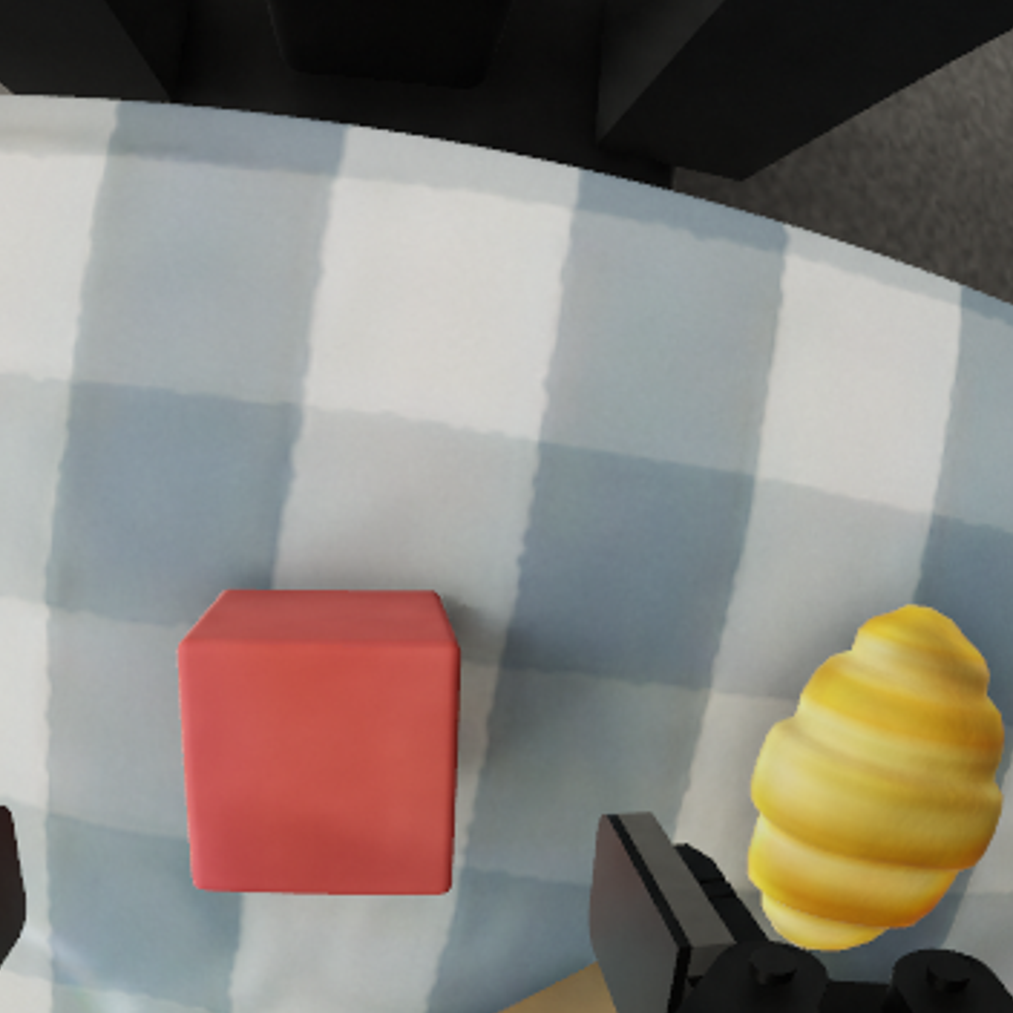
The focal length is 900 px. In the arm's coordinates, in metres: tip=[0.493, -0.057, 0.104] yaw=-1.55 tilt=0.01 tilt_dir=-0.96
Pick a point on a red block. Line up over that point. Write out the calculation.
Red block: pixel (358, 743)
Going straight down, the gripper lands at: (313, 780)
Gap right in the picture ≈ 0.007 m
Gap up in the picture ≈ 0.007 m
Picture right, in the arm's axes = (cos(yaw), sin(yaw)) = (cos(-1.55), sin(-1.55)) = (0.021, -1.000)
Picture up, in the arm's axes = (-sin(yaw), cos(yaw)) = (1.000, 0.021)
Move = gap right * picture right + gap up * picture up = 0.007 * (0.021, -1.000) + 0.007 * (1.000, 0.021) = (0.007, -0.007) m
Target = tip + move = (0.493, -0.057) + (0.007, -0.007) = (0.500, -0.064) m
Length of the move = sqrt(0.007^2 + (-0.007)^2) = 0.010 m
Lined up to begin with (within 0.02 m)? 0.010 < 0.02, so yes
